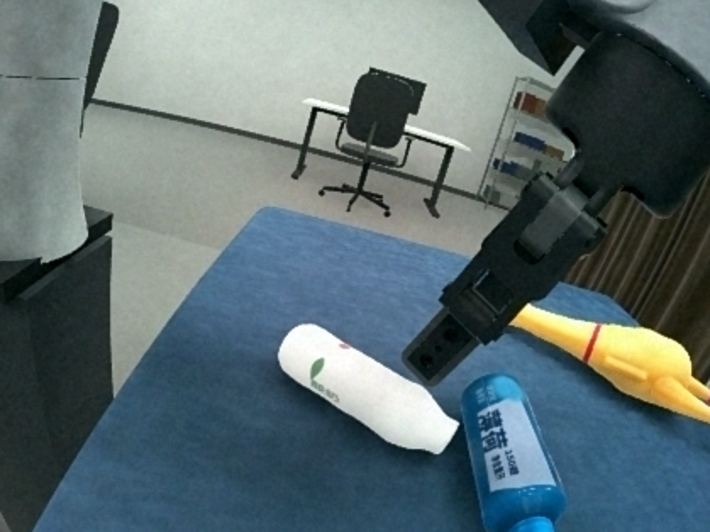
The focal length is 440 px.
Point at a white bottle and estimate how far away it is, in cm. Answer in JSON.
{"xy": [387, 405], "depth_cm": 23.7}
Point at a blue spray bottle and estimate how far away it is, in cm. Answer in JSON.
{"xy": [514, 436], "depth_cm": 21.4}
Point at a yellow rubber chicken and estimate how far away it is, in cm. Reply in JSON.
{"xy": [648, 373], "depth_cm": 34.0}
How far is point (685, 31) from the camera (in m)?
0.110
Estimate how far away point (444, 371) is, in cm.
18.6
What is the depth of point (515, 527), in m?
0.172
